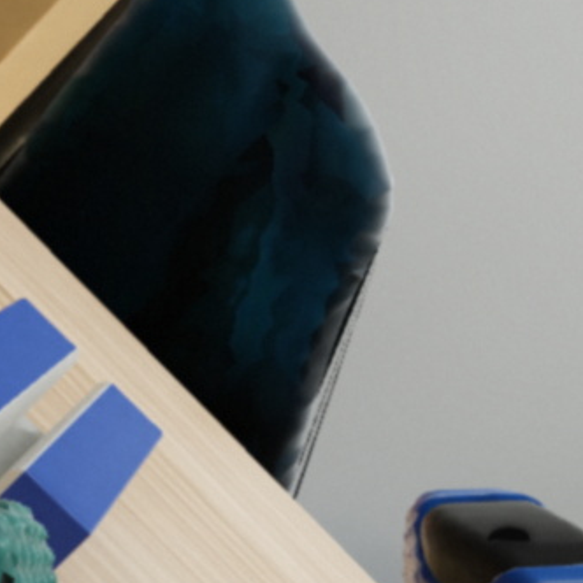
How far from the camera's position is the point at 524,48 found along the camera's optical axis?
1.386 meters

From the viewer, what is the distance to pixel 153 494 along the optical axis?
439mm

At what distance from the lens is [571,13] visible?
138.4cm

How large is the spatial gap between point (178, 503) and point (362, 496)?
51.00 inches

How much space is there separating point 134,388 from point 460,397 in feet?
3.999

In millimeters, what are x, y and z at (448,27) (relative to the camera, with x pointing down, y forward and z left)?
(-238, 1330, -142)

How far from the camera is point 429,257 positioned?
1.512m

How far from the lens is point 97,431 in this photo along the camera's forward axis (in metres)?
0.354

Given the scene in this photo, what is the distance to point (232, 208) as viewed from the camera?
0.589 meters

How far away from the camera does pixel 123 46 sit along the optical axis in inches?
23.09

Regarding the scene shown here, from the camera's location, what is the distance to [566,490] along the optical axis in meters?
1.918

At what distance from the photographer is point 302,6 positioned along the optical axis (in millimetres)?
1248

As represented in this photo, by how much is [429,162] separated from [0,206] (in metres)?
0.925

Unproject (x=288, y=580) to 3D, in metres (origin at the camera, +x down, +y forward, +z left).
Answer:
(0.094, 0.471, 0.001)

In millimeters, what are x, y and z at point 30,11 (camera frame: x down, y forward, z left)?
(-79, 426, 74)
